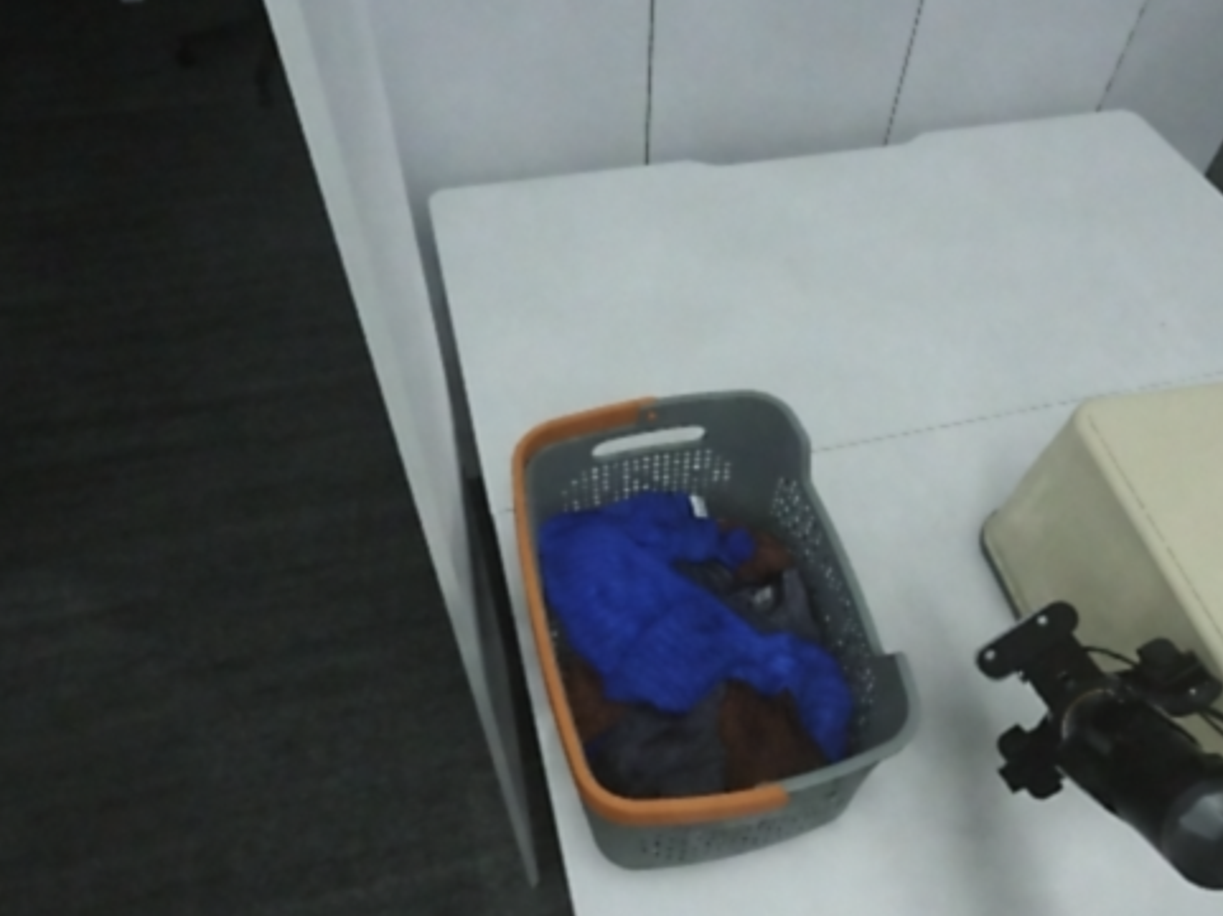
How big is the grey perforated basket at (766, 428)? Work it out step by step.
Actual span ≈ 40.1 cm
Edges: (633, 399), (780, 841)
Apparent span = √((780 - 633)² + (841 - 399)²) = 466 px
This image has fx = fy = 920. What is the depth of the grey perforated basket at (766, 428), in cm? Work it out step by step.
Depth = focal length × actual span / apparent span = 920 × 40.1 / 466 = 79.2 cm
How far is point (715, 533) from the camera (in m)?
0.920
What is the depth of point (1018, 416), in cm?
113.0
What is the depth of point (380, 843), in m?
1.495
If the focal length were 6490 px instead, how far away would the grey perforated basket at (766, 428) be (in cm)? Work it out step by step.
Depth = focal length × actual span / apparent span = 6490 × 40.1 / 466 = 558.5 cm
